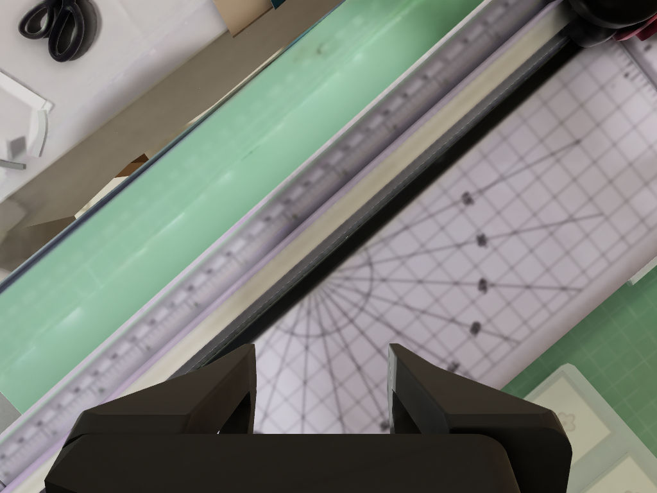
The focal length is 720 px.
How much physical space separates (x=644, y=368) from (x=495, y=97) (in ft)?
0.573

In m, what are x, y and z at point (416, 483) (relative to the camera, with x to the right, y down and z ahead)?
(0.013, 0.034, 0.104)

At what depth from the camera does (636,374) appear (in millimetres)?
362

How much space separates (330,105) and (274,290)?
0.105m

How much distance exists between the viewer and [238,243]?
0.916 ft

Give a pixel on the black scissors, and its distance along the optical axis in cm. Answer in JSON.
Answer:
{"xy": [62, 16], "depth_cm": 57.3}

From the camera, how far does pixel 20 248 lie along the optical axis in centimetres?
71.4

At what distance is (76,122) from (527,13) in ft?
1.408

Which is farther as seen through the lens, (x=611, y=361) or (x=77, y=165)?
(x=77, y=165)

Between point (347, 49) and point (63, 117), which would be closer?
point (347, 49)

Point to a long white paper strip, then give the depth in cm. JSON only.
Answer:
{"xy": [15, 89], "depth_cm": 58.8}

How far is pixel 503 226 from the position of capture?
0.927 feet

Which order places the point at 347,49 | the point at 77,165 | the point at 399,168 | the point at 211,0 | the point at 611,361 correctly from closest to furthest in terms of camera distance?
the point at 399,168
the point at 347,49
the point at 611,361
the point at 211,0
the point at 77,165

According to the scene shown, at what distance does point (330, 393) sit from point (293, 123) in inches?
5.07

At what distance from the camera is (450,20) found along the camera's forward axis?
0.336 m

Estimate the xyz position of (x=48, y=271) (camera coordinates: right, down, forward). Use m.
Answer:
(-0.134, 0.012, 0.344)

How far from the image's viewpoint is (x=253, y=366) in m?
0.189

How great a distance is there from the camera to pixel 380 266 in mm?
283

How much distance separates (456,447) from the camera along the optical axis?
111 millimetres
